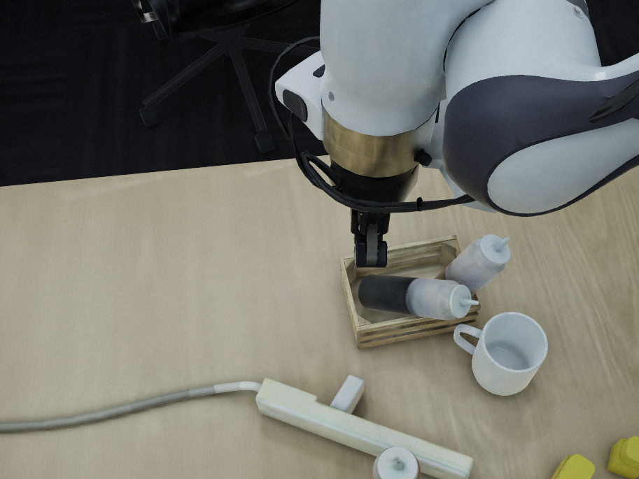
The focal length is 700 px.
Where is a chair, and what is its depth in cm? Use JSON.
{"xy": [172, 22], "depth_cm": 161.5}
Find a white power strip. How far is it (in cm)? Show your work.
Pixel: (343, 427)
Endpoints: (257, 393), (470, 472)
Size in the image = sqrt((470 - 257)**2 + (472 - 393)**2) = 227 px
Real size ~ 26.2 cm
Depth = focal length * real size / size in the image = 700 * 26.2 / 227 = 80.8 cm
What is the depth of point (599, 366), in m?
0.89
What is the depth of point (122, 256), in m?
0.99
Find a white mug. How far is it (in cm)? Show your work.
Pixel: (507, 368)
Endpoints: (472, 367), (542, 328)
Size in the image = sqrt((542 - 472)**2 + (367 - 328)**2) = 80 px
Real size ~ 10.0 cm
Depth = focal length * real size / size in the image = 700 * 10.0 / 80 = 87.5 cm
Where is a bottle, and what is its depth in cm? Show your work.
Pixel: (406, 295)
Endpoints: (406, 314), (410, 276)
Size in the image = sqrt((410 - 406)**2 + (314 - 276)**2) = 38 px
Real size ~ 4.7 cm
Depth = focal length * real size / size in the image = 700 * 4.7 / 38 = 86.6 cm
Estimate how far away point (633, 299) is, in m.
0.94
